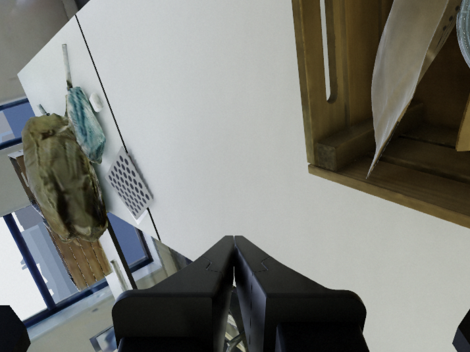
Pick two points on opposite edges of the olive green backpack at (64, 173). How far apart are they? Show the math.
Physical size ≈ 26.0 cm
Edge pixels: (28, 186), (92, 164)
Size in the image = √((92 - 28)² + (186 - 164)²) = 68 px
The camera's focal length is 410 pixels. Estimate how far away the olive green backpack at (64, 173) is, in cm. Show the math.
Depth = focal length × physical size / size in the image = 410 × 26.0 / 68 = 156.8 cm
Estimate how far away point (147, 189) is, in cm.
126.0
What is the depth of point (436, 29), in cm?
23.9
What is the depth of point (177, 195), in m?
1.096
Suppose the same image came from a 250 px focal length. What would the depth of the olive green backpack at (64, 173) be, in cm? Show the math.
Depth = focal length × physical size / size in the image = 250 × 26.0 / 68 = 95.6 cm
